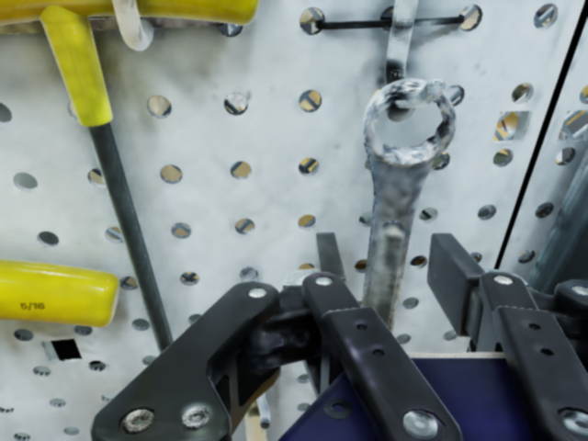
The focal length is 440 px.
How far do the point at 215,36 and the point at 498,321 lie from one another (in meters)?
0.112

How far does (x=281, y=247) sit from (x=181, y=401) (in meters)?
0.109

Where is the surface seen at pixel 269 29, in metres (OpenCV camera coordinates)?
(-0.008, -0.059, 0.137)

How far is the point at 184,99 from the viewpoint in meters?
0.146

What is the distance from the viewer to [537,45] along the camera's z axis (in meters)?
0.148

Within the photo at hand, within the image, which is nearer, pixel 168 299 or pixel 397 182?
pixel 397 182

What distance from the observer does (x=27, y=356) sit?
20.5 cm

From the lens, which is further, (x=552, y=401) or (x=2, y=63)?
(x=2, y=63)

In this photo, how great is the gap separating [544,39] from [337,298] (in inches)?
4.42

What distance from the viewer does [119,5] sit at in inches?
4.13

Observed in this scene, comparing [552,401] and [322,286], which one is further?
[322,286]

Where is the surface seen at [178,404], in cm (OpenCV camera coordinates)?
(-2.1, 3.3, 7.9)

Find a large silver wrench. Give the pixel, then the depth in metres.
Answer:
(398, 168), 0.132 metres

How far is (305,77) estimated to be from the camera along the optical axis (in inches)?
5.76

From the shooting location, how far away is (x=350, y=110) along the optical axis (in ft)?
0.507

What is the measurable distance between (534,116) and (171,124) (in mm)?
131

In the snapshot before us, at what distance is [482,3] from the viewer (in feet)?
0.454

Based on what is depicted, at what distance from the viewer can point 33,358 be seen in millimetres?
206
